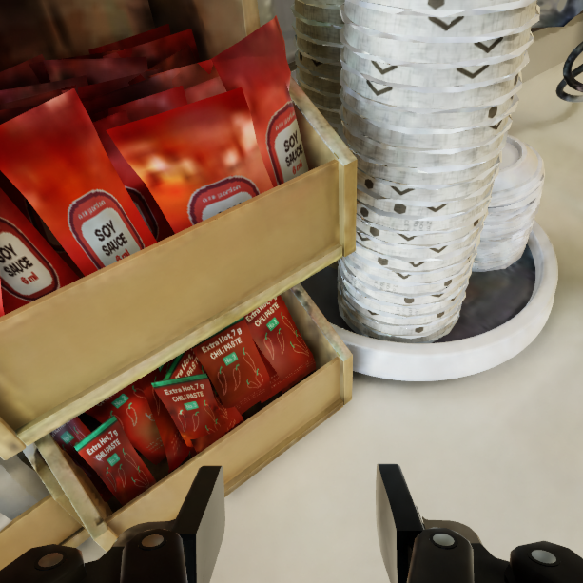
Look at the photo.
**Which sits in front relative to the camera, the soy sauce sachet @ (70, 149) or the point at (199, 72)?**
The soy sauce sachet @ (70, 149).

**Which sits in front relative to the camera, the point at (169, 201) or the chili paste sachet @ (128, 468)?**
The point at (169, 201).

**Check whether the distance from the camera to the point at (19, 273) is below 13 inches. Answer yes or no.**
Yes.

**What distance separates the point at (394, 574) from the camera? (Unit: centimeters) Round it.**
11 centimeters.

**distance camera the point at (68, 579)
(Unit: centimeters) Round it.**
9 centimeters.

